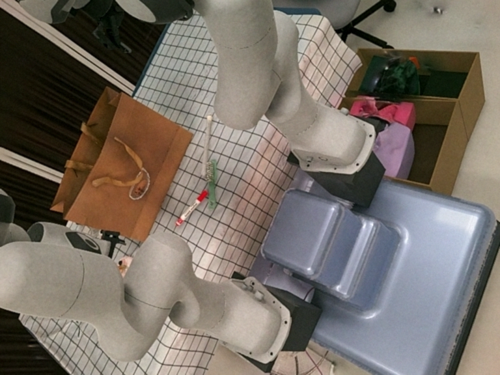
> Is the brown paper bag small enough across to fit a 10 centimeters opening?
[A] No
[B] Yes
[A]
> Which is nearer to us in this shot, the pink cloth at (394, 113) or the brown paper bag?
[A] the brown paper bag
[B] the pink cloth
[A]
